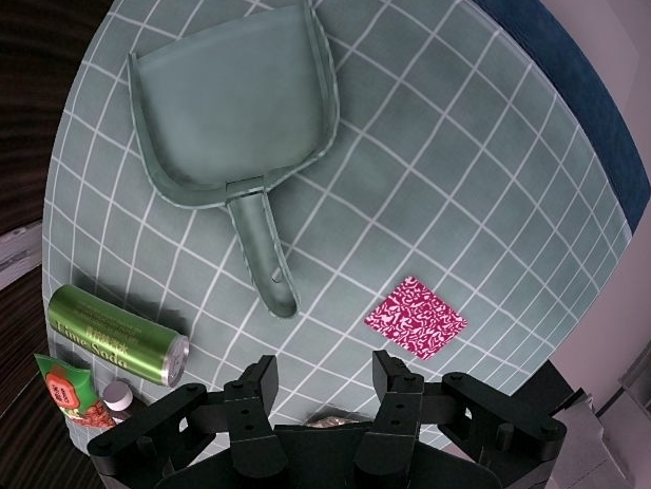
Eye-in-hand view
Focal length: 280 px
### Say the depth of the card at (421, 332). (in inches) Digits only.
9.1

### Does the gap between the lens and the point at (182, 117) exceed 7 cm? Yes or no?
yes

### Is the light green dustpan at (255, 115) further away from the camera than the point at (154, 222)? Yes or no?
no

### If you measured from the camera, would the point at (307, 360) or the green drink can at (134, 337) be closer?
green drink can at (134, 337)

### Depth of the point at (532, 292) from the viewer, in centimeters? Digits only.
22.3

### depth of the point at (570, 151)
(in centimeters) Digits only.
17.2

